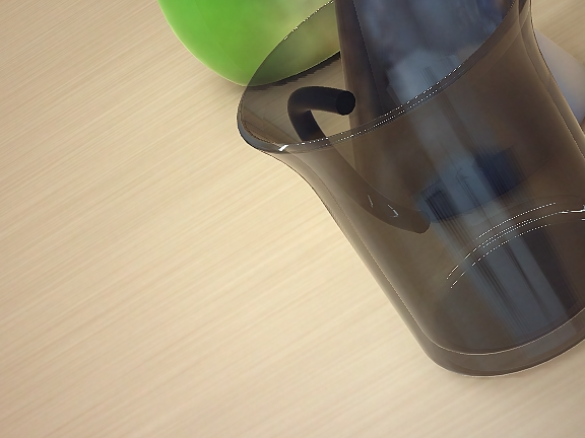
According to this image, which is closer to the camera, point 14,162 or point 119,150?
point 119,150

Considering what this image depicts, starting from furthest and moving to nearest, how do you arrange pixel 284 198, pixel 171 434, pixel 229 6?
1. pixel 229 6
2. pixel 284 198
3. pixel 171 434

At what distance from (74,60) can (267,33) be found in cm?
15.6

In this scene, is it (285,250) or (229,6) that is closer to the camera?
(285,250)

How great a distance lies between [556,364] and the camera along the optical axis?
0.276m

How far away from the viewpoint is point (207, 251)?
38.4 cm

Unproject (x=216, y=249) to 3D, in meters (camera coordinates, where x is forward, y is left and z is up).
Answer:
(0.382, 0.020, -0.008)

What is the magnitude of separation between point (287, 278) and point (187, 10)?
111mm

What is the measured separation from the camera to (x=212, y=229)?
0.392m

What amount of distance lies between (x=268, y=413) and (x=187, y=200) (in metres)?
0.114

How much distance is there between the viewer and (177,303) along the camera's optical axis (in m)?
0.371

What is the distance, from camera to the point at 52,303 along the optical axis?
1.341 ft

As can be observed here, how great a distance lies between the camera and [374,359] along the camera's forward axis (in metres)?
0.308

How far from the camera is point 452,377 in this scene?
0.289 metres

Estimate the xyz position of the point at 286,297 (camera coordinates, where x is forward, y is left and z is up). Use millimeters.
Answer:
(345, 1, -18)

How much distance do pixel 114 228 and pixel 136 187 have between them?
0.019 m

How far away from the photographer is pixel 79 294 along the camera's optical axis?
404 mm
